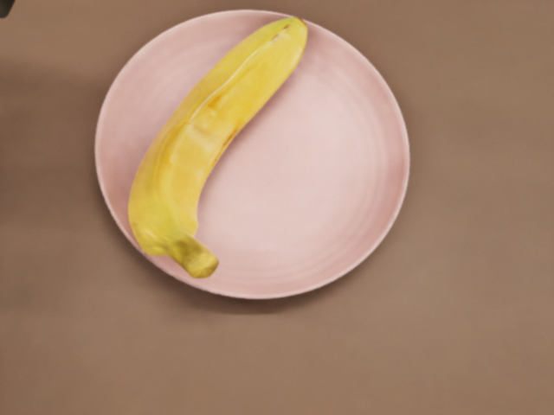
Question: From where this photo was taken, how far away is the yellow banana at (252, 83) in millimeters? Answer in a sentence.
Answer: From the viewpoint of this photo, the yellow banana at (252, 83) is 299 mm away.

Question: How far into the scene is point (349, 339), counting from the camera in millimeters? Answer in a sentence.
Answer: From the lens, point (349, 339) is about 293 mm away.

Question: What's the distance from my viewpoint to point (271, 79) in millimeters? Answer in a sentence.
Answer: In this image, the depth of point (271, 79) is roughly 305 mm.

